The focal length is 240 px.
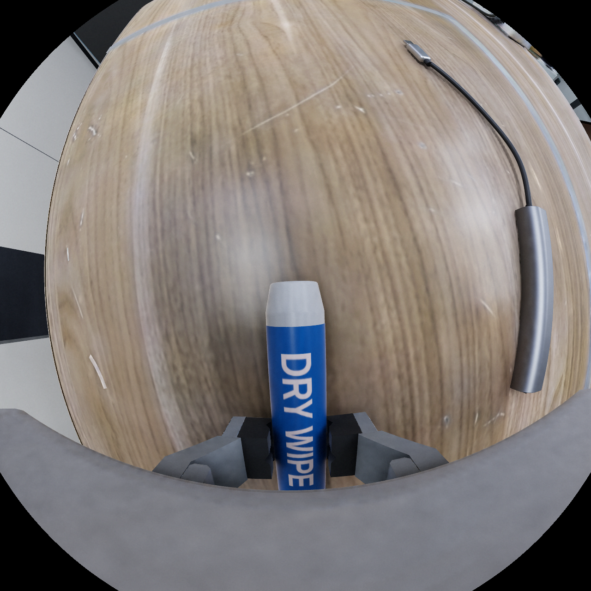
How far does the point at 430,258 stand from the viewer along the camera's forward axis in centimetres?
9.8

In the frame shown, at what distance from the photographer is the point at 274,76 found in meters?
0.101

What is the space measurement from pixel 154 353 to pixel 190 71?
0.188 meters

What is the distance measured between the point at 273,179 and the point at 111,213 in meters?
0.095

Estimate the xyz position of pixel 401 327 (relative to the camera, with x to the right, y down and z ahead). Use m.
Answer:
(0.047, 0.014, 0.098)

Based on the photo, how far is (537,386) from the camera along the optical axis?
0.079m

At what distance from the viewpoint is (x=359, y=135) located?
10.0 cm

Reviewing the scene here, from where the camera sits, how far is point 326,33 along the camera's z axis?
0.335ft

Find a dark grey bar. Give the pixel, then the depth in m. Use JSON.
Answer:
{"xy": [539, 282], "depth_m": 0.083}

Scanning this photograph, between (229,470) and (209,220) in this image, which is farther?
(209,220)

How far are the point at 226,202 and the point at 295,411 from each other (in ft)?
0.296

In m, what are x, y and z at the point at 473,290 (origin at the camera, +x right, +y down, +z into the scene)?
(0.090, -0.003, 0.097)

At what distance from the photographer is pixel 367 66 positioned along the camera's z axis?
10.1cm

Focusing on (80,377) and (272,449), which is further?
(80,377)

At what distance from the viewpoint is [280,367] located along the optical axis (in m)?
0.067

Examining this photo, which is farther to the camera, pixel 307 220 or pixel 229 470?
pixel 307 220

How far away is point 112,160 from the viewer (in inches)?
4.01

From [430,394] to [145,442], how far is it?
0.512 ft
